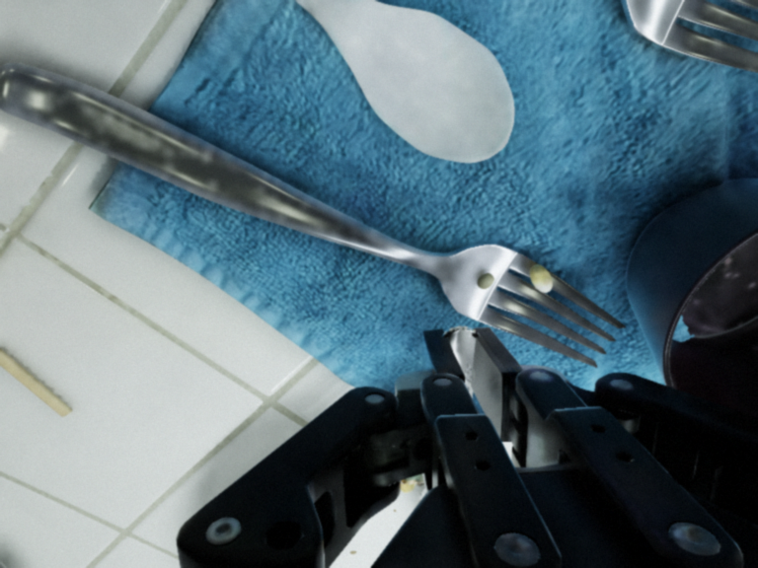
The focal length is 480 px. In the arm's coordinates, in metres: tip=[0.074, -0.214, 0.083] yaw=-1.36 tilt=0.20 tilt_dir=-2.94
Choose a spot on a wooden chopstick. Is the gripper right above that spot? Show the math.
Wooden chopstick: pixel (9, 366)
Where the gripper would land: (445, 324)
Gap right in the image ≈ -0.168 m
Gap up in the image ≈ -0.010 m
Image right, in the arm's axes = (cos(yaw), sin(yaw)) = (cos(-1.36), sin(-1.36)) = (0.209, -0.978)
Image up, in the arm's axes = (-sin(yaw), cos(yaw)) = (0.978, 0.209)
Move = gap right * image right + gap up * image up = -0.168 * (0.209, -0.978) + (-0.010) * (0.978, 0.209) = (-0.045, 0.162) m
Goal = tip + move = (0.074, -0.214) + (-0.045, 0.162) = (0.029, -0.052) m
Distance to move = sqrt((-0.045)^2 + 0.162^2) = 0.168 m
Lined up (within 0.02 m)? 0.168 >= 0.02, so no
